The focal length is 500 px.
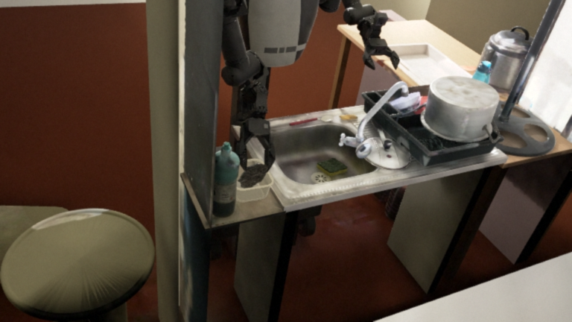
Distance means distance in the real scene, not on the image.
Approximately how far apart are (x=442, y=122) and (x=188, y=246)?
3.499 feet

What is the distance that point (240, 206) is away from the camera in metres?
1.61

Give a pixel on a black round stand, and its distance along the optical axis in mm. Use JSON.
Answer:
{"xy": [541, 147], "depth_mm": 2149}

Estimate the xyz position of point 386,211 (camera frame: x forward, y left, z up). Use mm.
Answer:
(2874, -580, -289)

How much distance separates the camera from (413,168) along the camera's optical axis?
189.0 centimetres

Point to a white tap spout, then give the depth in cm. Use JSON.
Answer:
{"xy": [367, 118], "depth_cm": 158.8}

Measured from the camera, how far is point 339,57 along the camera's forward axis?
3.13 metres

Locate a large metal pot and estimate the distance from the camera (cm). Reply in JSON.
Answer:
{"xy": [463, 107], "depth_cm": 184.1}

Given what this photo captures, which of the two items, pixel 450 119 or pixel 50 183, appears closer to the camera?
pixel 450 119

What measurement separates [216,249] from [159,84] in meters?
1.16

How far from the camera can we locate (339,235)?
8.917ft

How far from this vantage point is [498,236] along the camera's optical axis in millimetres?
2775

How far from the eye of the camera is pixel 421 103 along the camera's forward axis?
218.0 cm

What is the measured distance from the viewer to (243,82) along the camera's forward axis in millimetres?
1593

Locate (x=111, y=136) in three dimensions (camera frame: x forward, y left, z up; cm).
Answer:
(317.8, 111.0, 15.9)

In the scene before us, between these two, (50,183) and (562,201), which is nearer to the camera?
(562,201)

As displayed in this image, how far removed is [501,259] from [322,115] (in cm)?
140.4

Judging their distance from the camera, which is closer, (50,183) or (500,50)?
(500,50)

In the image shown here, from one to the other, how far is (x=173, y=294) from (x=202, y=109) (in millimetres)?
713

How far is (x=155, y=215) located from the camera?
5.907 feet
